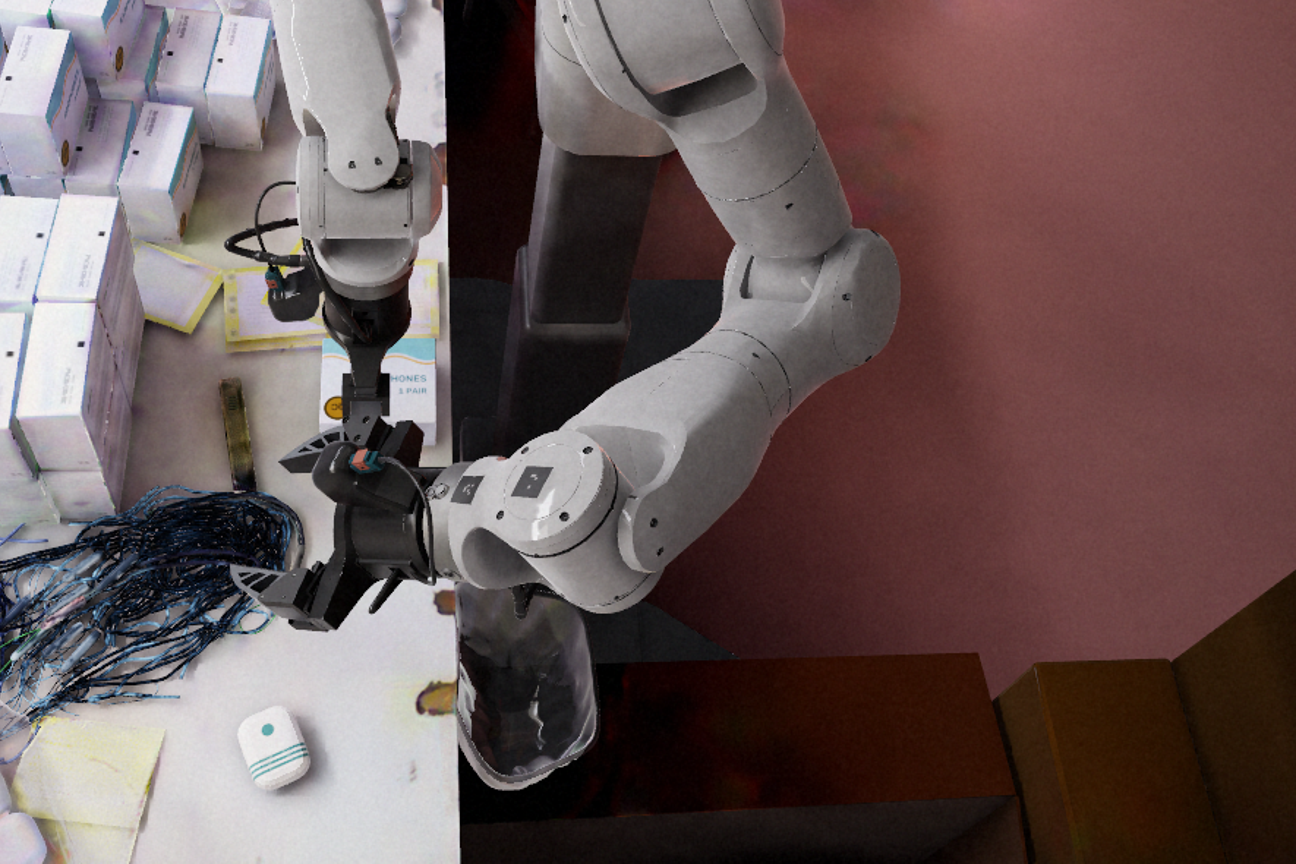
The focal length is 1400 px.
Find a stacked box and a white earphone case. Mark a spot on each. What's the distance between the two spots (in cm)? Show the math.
Stacked box: pixel (81, 369), depth ≈ 108.2 cm
White earphone case: pixel (270, 753), depth ≈ 109.8 cm
Difference across the image ≈ 33.2 cm
Depth difference = 109.8 − 108.2 = 1.6 cm
Distance = √(difference across the image² + depth difference²) = √(33.2² + 1.6²) = 33.2 cm
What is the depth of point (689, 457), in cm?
84.7
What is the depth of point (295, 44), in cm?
102.9
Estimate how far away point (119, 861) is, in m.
1.057
